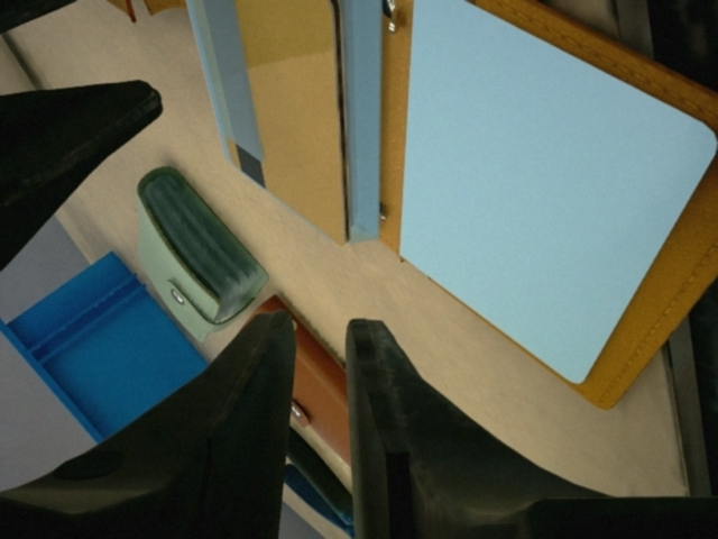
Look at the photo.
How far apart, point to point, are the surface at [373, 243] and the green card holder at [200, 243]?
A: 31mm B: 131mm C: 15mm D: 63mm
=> B
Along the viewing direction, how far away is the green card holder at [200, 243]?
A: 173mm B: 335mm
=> B
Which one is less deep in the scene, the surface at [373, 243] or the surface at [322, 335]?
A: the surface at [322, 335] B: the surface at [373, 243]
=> B
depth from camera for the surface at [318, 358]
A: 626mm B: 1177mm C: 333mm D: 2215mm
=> C
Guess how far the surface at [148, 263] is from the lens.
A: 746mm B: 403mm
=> B
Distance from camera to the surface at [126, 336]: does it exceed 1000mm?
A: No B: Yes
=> A
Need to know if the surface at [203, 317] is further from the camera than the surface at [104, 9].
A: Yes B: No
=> A
